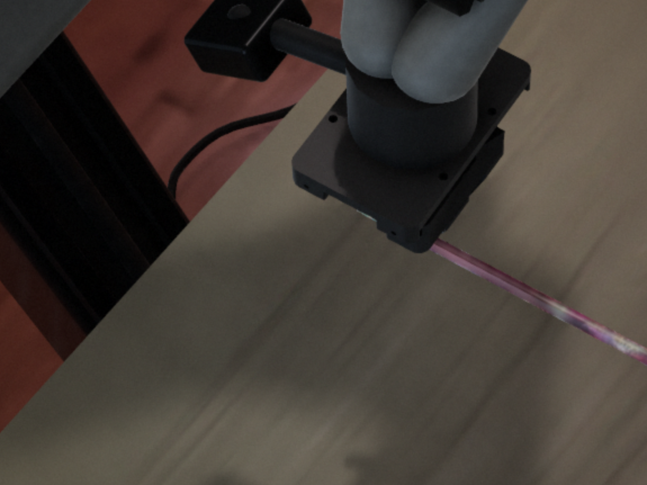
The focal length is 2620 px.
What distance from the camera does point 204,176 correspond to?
2499 mm

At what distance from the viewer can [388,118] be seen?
43.52 inches

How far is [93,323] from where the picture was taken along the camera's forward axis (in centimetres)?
167.3

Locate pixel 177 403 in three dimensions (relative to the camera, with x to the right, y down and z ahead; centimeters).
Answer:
(-7.7, 8.4, 137.7)

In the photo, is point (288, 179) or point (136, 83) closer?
point (288, 179)

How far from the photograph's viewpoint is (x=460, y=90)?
3.586 ft

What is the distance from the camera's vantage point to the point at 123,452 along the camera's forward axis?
1371mm

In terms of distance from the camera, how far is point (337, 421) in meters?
1.33

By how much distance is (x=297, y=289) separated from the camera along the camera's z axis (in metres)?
1.39

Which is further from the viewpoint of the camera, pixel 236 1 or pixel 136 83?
pixel 136 83

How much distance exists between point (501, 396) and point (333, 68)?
24.1 centimetres

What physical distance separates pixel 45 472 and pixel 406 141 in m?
0.36

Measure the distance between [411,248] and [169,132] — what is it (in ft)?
4.66

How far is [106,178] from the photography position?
1627mm

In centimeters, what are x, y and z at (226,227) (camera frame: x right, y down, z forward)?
(-5.3, -0.8, 143.5)

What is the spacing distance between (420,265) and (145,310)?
15.6 centimetres

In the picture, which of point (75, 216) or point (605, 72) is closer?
point (605, 72)
